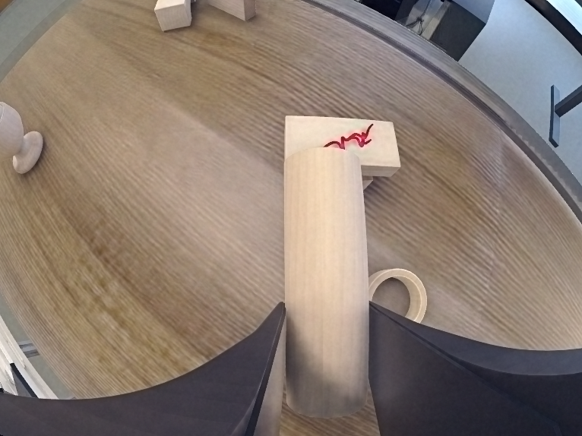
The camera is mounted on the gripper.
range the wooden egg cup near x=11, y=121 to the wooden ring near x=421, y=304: 32.8 centimetres
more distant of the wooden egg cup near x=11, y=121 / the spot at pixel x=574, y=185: the spot at pixel x=574, y=185
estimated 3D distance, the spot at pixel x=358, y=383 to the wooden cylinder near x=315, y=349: 2.0 centimetres
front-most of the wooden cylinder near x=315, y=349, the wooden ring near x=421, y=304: the wooden cylinder
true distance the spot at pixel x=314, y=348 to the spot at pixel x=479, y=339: 16.6 centimetres
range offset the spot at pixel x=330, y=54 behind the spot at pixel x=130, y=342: 5.8 centimetres
